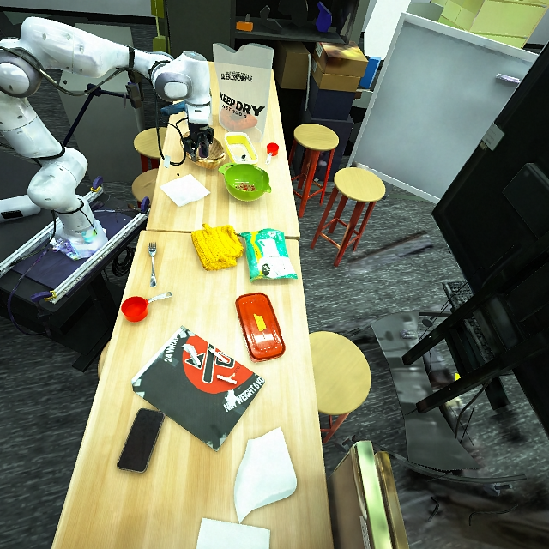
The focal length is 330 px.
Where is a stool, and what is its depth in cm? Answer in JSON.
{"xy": [358, 189], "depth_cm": 209.2}
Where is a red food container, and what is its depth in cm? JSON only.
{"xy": [265, 334], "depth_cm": 101.6}
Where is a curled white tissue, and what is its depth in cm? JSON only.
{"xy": [259, 473], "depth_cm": 79.3}
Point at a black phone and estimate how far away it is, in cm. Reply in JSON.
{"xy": [131, 461], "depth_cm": 76.8}
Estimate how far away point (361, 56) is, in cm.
242.6
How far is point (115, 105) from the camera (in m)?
2.307
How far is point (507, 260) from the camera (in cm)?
128.4
